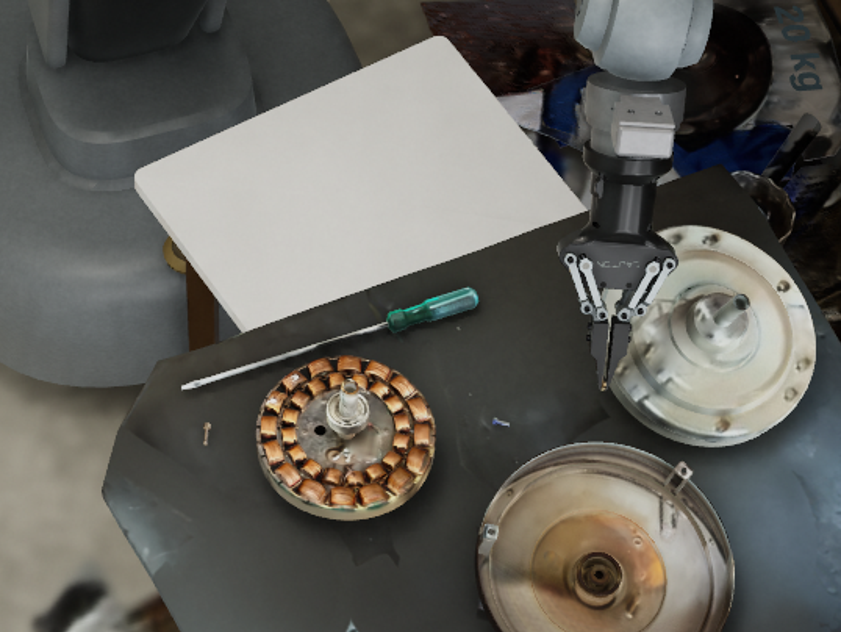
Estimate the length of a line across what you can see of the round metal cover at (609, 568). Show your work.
Physical span ~ 21.0 cm
Edges: (475, 568), (734, 568)
Span in pixels = 734 - 475 = 259 px
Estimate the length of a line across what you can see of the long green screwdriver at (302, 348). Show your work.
Physical span ~ 26.6 cm
Edges: (181, 386), (477, 295)
Span in pixels = sqrt((477 - 181)**2 + (386 - 295)**2) = 310 px
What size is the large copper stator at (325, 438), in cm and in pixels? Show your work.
Physical span ~ 14.6 cm
Edges: (256, 438), (436, 438)
Span in pixels = 436 - 256 = 180 px
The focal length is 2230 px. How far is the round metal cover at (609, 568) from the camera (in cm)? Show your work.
Distance = focal length * physical span / span in pixels = 2230 * 21.0 / 259 = 180.8 cm
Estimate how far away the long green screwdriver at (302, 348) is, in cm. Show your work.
Distance = focal length * physical span / span in pixels = 2230 * 26.6 / 310 = 191.3 cm
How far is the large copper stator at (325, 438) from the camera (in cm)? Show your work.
Distance = focal length * physical span / span in pixels = 2230 * 14.6 / 180 = 180.9 cm
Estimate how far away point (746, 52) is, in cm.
277.3
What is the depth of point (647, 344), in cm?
183.1
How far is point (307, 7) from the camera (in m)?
2.719
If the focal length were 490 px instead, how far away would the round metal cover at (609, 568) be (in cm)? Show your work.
Distance = focal length * physical span / span in pixels = 490 * 21.0 / 259 = 39.7 cm
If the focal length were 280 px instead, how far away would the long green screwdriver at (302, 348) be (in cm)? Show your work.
Distance = focal length * physical span / span in pixels = 280 * 26.6 / 310 = 24.0 cm
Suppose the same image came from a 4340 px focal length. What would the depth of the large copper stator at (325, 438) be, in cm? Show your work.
Distance = focal length * physical span / span in pixels = 4340 * 14.6 / 180 = 352.0 cm
